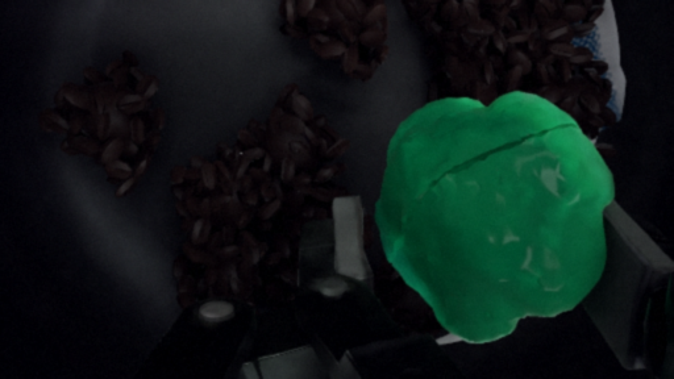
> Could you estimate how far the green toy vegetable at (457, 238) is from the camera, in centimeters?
about 14.3 cm
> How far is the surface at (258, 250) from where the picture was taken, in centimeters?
about 24.9 cm
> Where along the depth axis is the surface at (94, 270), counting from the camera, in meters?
about 0.265 m
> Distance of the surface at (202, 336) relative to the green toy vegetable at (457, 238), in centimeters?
about 5.6 cm
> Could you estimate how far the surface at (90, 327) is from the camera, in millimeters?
about 253 mm
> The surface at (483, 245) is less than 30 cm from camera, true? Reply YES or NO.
YES
